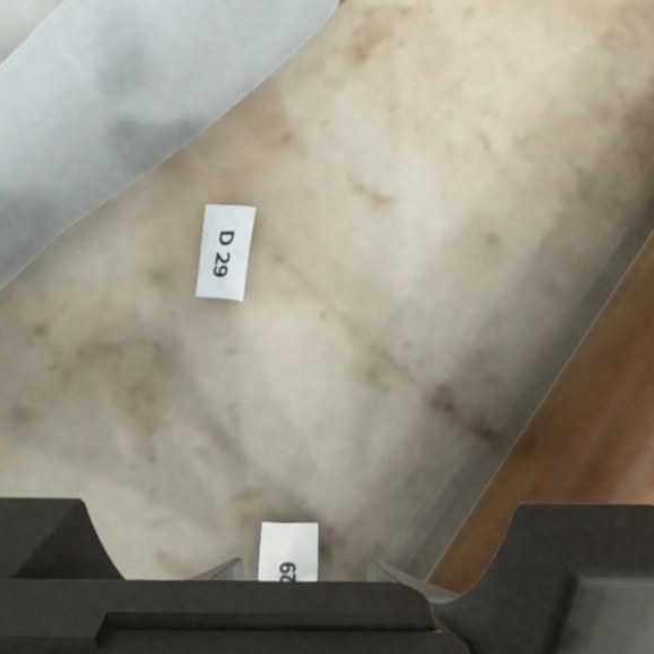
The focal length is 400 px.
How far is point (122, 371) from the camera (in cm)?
15.5
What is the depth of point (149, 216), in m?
0.157
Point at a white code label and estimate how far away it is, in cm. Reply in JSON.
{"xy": [216, 257], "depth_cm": 15.5}
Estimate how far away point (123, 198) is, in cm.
15.7
